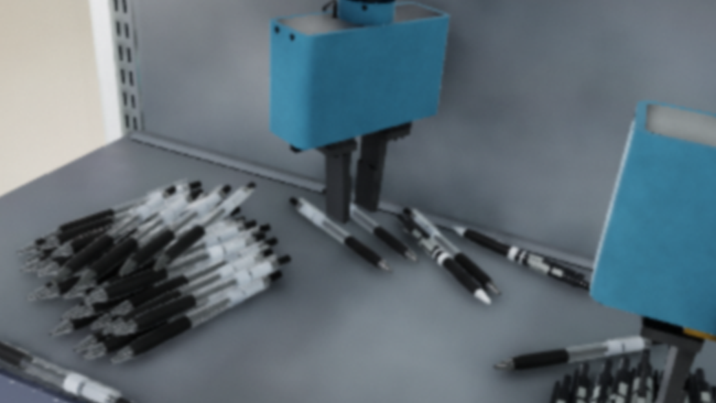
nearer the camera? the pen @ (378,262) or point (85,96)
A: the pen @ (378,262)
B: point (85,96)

A

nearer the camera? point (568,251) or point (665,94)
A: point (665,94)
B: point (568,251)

A

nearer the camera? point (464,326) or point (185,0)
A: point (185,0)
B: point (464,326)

B

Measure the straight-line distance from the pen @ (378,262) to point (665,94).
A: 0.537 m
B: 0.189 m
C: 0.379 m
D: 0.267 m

D

